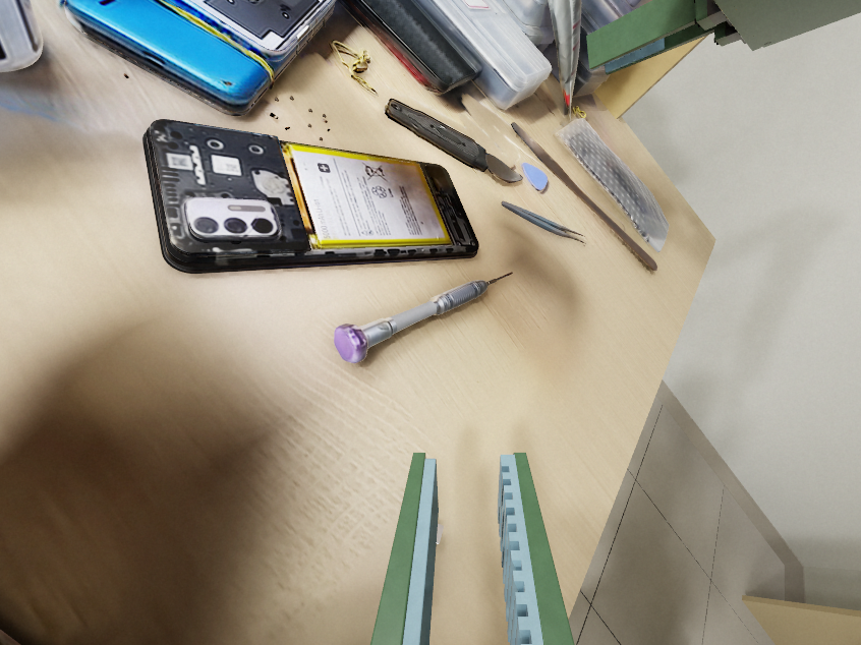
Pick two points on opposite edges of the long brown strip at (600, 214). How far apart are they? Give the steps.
Actual span ≈ 21.3 cm
Edges: (510, 124), (657, 270)
Span in the image = √((657 - 510)² + (270 - 124)²) = 207 px
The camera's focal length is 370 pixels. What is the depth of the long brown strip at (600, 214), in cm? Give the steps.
Depth = focal length × actual span / span in the image = 370 × 21.3 / 207 = 38.1 cm
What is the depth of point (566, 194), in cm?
36.4
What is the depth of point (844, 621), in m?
1.21
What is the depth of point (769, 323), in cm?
132.2
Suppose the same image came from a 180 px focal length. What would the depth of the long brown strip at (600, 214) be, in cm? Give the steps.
Depth = focal length × actual span / span in the image = 180 × 21.3 / 207 = 18.5 cm
